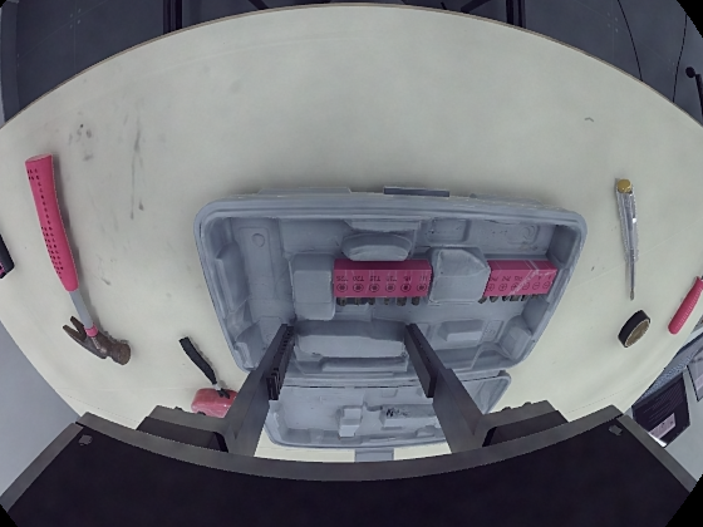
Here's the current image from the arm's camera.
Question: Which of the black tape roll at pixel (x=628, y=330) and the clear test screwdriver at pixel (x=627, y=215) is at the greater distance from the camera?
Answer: the black tape roll

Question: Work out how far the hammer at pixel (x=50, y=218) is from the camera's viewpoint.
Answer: roughly 0.114 meters

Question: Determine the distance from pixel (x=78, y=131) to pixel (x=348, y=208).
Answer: roughly 0.164 meters

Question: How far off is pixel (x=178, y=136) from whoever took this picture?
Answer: roughly 0.112 meters

